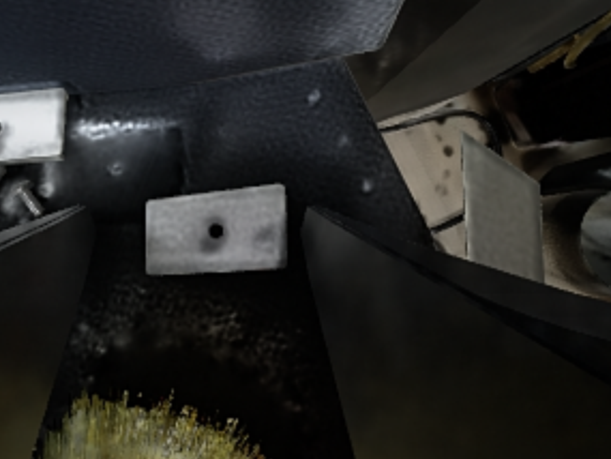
Please determine how far apart pixel [399, 194] and pixel [78, 318] are. Report lengths in inches. 3.7
Need depth of pixel [515, 397] from the camera. Report lengths in inches. 1.8
Pick the farther one: pixel [399, 194] or pixel [78, 318]. pixel [399, 194]
Quick one: depth of pixel [136, 206]? Report lengths in inches. 4.1
